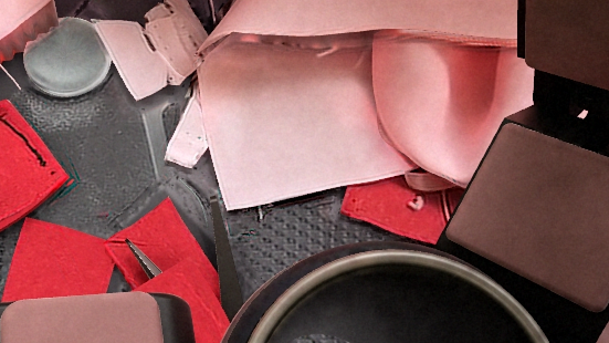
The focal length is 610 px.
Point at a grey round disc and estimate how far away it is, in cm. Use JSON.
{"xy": [86, 58], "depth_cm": 24.9}
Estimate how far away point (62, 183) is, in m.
0.24
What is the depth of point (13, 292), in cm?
23.0
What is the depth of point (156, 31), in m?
0.25
